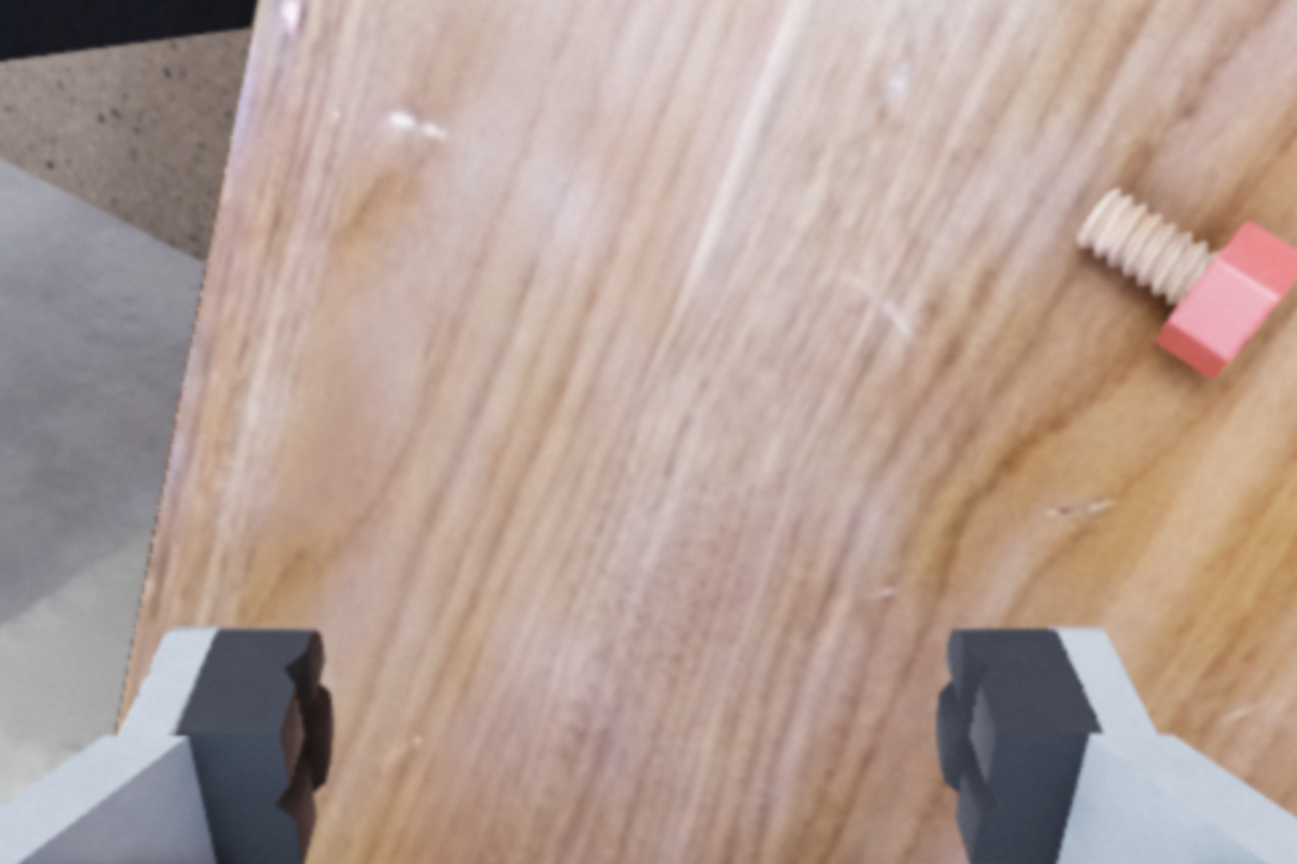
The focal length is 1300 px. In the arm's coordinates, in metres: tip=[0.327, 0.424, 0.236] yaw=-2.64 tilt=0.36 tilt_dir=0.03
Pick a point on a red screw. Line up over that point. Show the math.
Red screw: at (1231, 300)
Where the gripper would land: (848, 312)
Error right in the image ≈ 0.066 m
Error up in the image ≈ 0.014 m
Image right, in the arm's axes = (cos(yaw), sin(yaw)) = (cos(-2.64), sin(-2.64)) = (-0.877, -0.481)
Image up, in the arm's axes = (-sin(yaw), cos(yaw)) = (0.481, -0.877)
Move = error right · image right + error up · image up = 0.066 · (-0.877, -0.481) + 0.014 · (0.481, -0.877) = (-0.051, -0.044) m
Goal = tip + move = (0.327, 0.424) + (-0.051, -0.044) = (0.276, 0.380) m
Length of the move = √((-0.051)² + (-0.044)²) = 0.067 m
Lined up already (within 0.02 m)? 0.067 ≥ 0.02, so no
